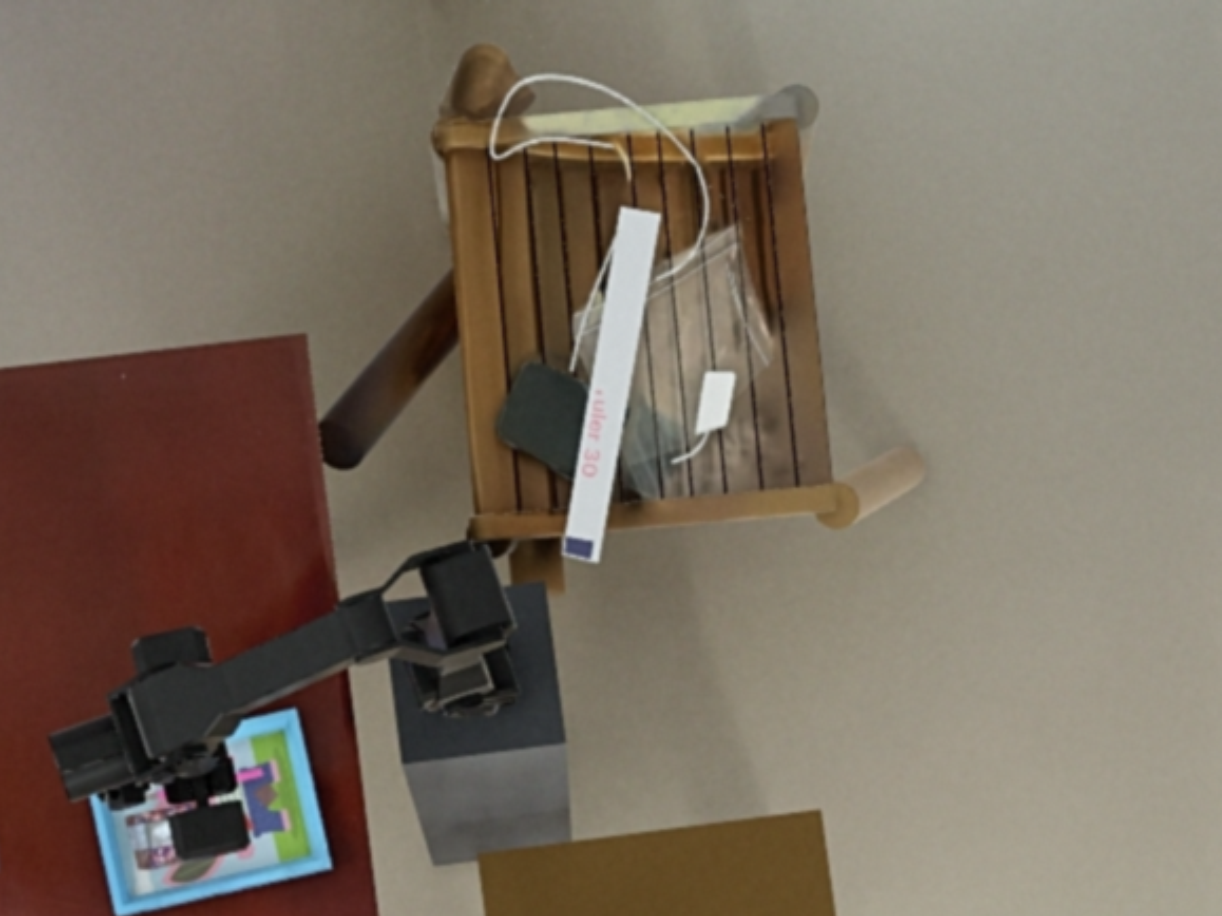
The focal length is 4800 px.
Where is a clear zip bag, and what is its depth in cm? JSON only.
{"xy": [727, 334], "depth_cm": 444.2}
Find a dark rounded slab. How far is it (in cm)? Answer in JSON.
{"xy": [554, 408], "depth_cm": 442.2}
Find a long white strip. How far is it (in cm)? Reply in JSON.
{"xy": [604, 397], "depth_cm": 441.9}
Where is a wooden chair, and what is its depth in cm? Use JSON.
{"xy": [520, 275], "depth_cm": 446.1}
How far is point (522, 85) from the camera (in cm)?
451.5
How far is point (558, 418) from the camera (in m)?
4.42
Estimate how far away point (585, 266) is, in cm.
446.1
